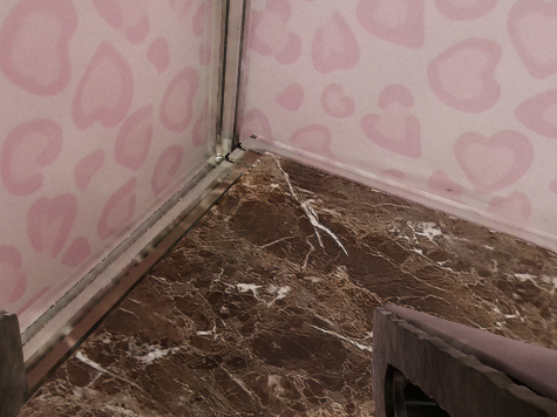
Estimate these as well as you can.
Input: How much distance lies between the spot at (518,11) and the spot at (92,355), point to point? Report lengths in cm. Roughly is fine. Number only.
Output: 44
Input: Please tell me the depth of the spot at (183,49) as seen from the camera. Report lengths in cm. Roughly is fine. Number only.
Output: 50
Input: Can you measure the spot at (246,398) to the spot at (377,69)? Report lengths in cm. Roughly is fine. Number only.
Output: 34
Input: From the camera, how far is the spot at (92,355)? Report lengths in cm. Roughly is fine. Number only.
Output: 35
